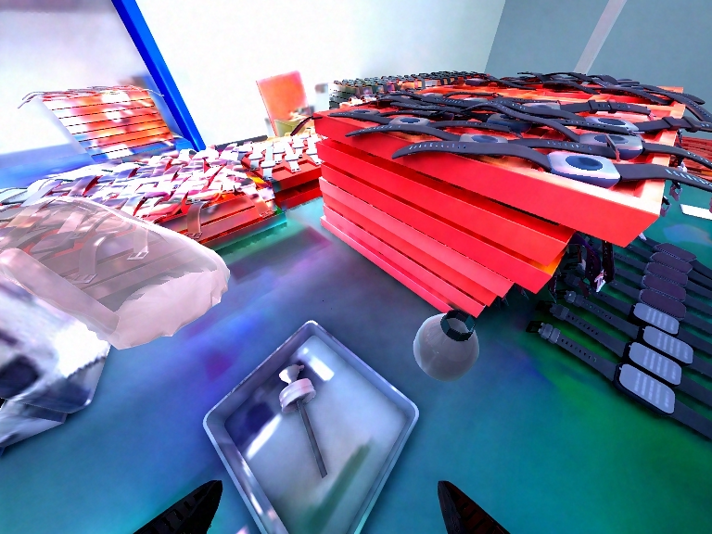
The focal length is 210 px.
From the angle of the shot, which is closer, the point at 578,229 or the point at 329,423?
the point at 578,229

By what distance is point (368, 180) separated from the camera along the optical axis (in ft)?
0.95

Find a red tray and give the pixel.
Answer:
(451, 293)

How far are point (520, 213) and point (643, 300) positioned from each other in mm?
301

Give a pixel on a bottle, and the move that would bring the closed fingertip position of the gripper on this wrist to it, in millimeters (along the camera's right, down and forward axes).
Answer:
(443,344), offset (100, -14, 103)

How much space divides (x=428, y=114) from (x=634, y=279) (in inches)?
16.33

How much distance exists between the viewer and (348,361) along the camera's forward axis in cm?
25.4

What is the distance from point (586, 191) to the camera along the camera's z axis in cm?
14.2

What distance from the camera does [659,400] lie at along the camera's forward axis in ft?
0.71

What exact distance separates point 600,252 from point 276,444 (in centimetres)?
57.8

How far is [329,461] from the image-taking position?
0.20m

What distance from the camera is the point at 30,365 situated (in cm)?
19.8

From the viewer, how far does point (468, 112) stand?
24.9cm

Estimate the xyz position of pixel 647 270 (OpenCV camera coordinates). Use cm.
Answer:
(47.3, 0.5, 34.0)

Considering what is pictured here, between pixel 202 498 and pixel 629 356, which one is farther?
pixel 629 356

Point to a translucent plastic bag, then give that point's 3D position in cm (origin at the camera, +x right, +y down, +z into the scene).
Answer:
(94,262), at (-27.6, -0.4, 22.1)

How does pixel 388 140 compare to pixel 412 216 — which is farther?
pixel 412 216

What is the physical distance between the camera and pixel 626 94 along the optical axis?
327mm

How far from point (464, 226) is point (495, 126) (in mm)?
111

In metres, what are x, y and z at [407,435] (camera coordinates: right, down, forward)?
(0.046, 0.150, 0.187)

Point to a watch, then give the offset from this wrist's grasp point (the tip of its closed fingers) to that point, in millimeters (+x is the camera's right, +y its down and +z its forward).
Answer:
(657, 371), offset (347, 23, 124)
